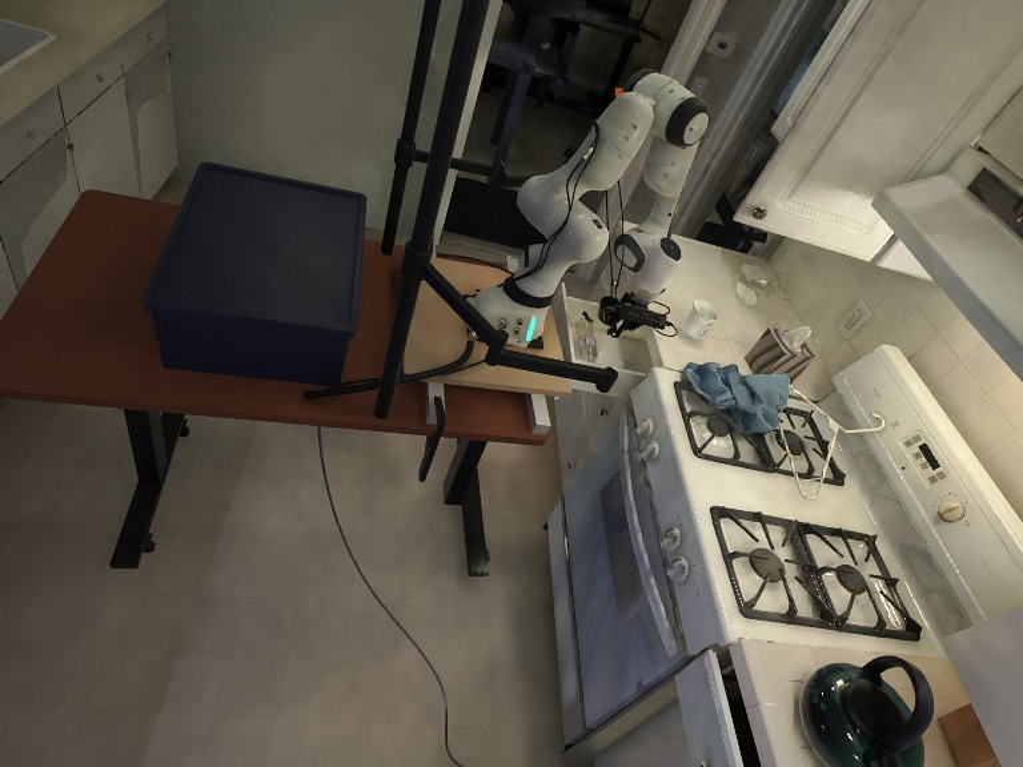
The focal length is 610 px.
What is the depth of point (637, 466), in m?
1.64
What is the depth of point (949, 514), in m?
1.35
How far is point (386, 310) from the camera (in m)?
1.62
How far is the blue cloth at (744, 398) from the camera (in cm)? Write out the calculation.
Actual size ~ 22.9 cm
Edges: (696, 390), (785, 406)
Apparent size = sqrt((785 - 696)**2 + (406 - 390)**2) = 90 px
Distance from the camera = focal length * actual size / apparent size = 610 * 22.9 / 90 = 155.2 cm
